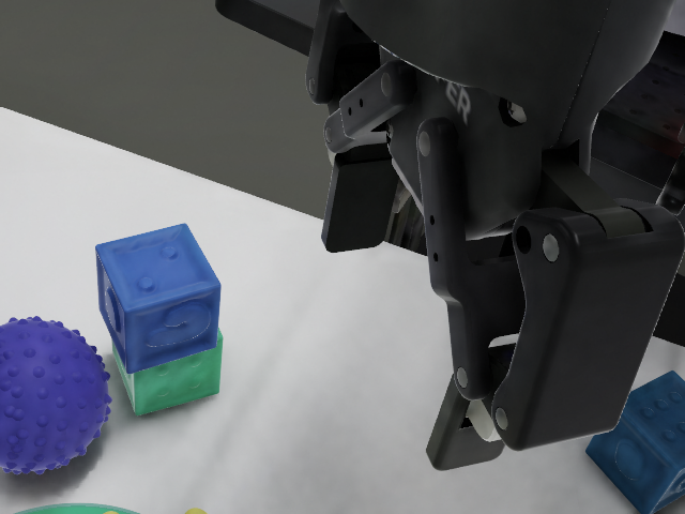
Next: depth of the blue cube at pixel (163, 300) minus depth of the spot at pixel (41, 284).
Around -13.8cm.
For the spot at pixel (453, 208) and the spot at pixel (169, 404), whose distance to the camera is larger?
The spot at pixel (169, 404).
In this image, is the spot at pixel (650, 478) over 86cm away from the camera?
No.
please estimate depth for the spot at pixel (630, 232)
Around 18.7cm.
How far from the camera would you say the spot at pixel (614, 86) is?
Around 20.1cm.
